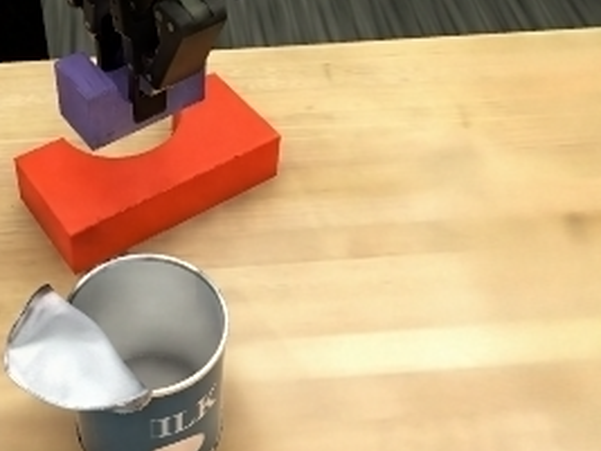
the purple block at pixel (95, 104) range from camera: 476 mm.
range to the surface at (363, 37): 2352 mm.
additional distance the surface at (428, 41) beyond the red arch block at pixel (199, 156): 155 mm.
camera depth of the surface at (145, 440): 432 mm.
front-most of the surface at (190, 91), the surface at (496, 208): The surface at (190, 91).
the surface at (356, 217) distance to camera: 597 mm.
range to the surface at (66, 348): 394 mm.
